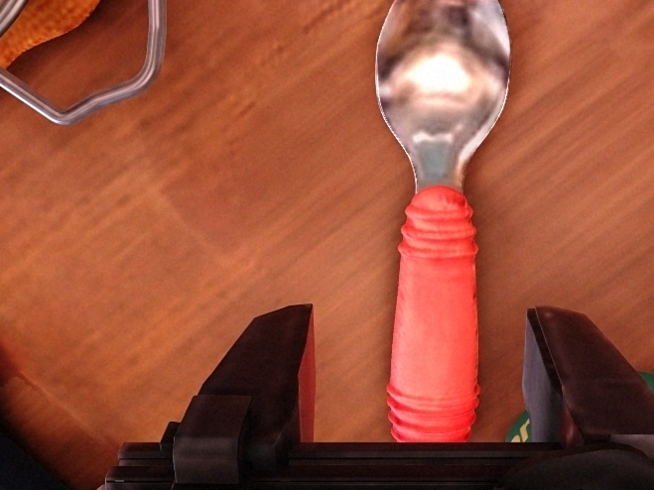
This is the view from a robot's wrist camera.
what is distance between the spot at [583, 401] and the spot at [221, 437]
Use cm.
5.7 centimeters
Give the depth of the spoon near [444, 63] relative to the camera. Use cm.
18.2 centimeters
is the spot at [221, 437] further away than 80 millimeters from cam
yes
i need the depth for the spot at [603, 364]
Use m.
0.136 meters
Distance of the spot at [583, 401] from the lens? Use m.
0.126 meters
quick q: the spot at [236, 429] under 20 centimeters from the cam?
yes
